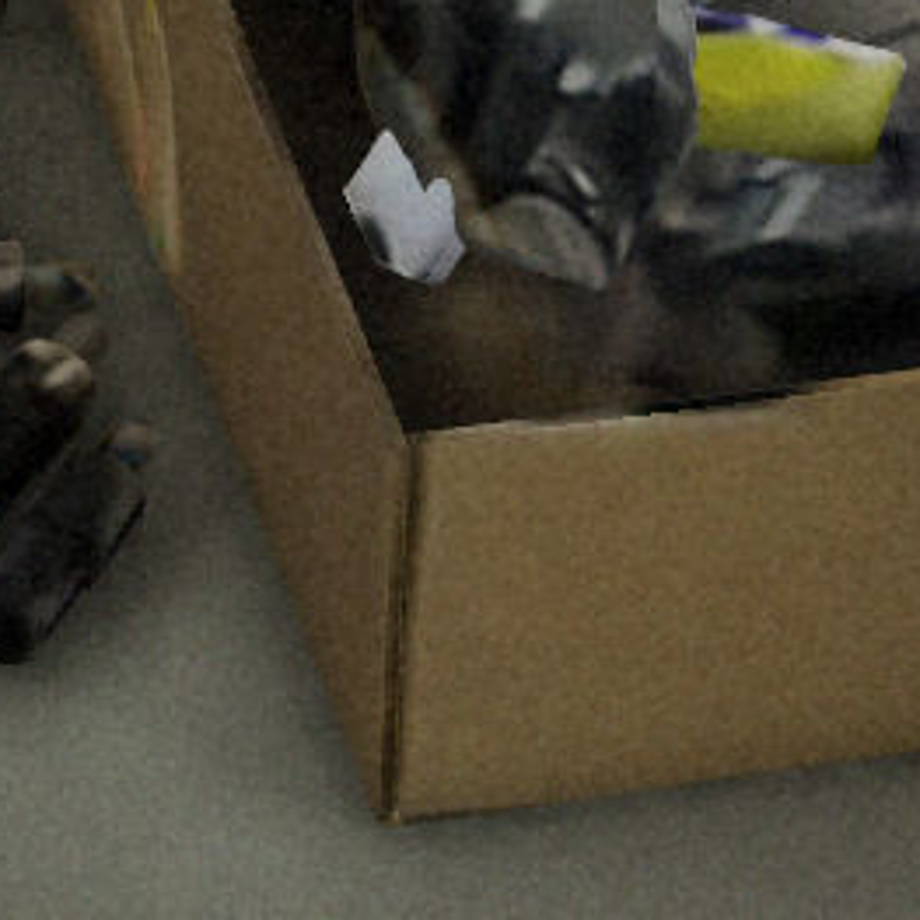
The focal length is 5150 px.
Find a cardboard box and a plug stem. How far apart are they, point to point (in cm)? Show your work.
Cardboard box: pixel (473, 554), depth ≈ 83.4 cm
Plug stem: pixel (85, 505), depth ≈ 90.6 cm
Gap in the image plane ≈ 6.3 cm
Depth gap = 90.6 - 83.4 = 7.2 cm
Straight-line distance = √(gap in the image plane² + depth gap²) = √(6.3² + 7.2²) = 9.6 cm
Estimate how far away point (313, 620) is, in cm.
89.9
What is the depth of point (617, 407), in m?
0.85
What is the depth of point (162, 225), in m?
0.98
